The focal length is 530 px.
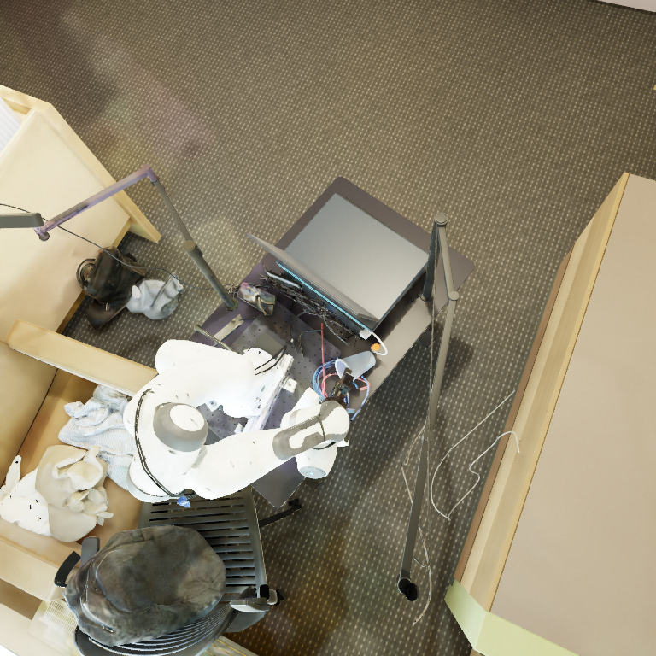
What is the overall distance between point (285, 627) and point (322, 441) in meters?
1.301

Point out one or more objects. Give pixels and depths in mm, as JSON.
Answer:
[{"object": "white cloth", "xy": [7, 490], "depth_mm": 1993}, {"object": "crumpled cloth", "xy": [142, 299], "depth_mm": 2569}, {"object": "open laptop", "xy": [325, 251], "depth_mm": 1710}, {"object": "bag", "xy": [182, 571], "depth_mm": 1720}, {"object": "handbag", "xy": [102, 278], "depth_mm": 2400}]

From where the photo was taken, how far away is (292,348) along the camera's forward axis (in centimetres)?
174.8

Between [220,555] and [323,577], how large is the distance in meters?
0.523

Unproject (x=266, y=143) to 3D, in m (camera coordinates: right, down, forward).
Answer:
(-0.332, -0.988, 2.865)

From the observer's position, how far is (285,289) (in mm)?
1831

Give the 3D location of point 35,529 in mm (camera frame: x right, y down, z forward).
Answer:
(-1035, 711, 1888)

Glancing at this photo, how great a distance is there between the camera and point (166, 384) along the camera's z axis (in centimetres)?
112.9

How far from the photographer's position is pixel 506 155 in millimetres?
2712

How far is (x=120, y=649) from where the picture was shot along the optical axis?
4.724 ft

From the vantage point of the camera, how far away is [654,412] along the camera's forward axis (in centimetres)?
149.7

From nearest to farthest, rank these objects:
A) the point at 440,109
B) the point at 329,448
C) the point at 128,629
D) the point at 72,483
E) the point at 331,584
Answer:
the point at 329,448
the point at 128,629
the point at 72,483
the point at 331,584
the point at 440,109

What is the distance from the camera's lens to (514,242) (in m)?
2.560

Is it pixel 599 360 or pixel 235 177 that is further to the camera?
pixel 235 177

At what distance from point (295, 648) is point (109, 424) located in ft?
3.730

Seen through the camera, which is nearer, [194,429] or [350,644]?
[194,429]

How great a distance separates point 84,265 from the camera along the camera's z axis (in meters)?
2.373

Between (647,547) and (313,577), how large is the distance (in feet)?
4.157
